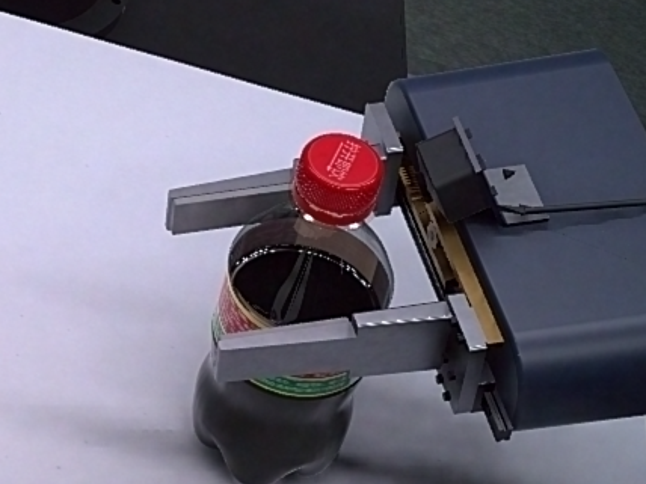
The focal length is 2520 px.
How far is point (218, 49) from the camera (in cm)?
162.9
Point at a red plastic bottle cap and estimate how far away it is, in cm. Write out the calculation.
Location: (338, 163)
Edges: (297, 163), (380, 183)
Span in pixels = √((380 − 297)² + (183 − 163)²) = 85 px
Actual span ≈ 3.0 cm
Distance from the camera = focal length × actual span / span in pixels = 2520 × 3.0 / 85 = 88.9 cm
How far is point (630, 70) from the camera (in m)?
2.453
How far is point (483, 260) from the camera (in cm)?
90.5
